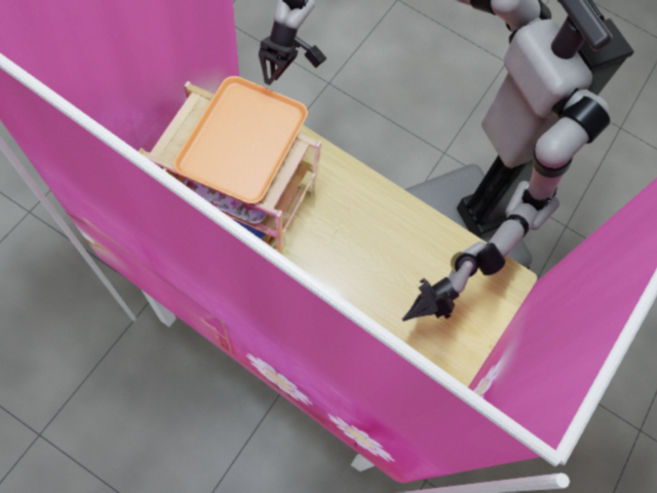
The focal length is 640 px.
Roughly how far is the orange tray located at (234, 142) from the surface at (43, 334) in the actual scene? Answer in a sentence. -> distance from the orange tray located at (234, 142) to the surface at (43, 334) is roughly 1.29m
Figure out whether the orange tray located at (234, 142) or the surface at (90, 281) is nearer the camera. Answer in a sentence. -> Of the surface at (90, 281) and the orange tray located at (234, 142), nearest the camera position is the orange tray located at (234, 142).
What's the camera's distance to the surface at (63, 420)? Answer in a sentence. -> In this image, the depth of the surface at (63, 420) is roughly 2.26m.
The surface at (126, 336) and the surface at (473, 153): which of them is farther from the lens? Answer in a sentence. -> As for the surface at (126, 336) and the surface at (473, 153), the farther away is the surface at (473, 153).
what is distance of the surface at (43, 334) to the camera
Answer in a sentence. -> The surface at (43, 334) lies at roughly 2.36m from the camera.
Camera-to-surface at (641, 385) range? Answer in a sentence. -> Seen from the camera, the surface at (641, 385) lies at a depth of 2.45m.
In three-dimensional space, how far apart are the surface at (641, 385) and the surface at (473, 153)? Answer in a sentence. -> The distance separating the surface at (641, 385) and the surface at (473, 153) is roughly 1.15m.
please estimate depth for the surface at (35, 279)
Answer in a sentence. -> Along the camera's viewing axis, the surface at (35, 279) is 2.44m out.
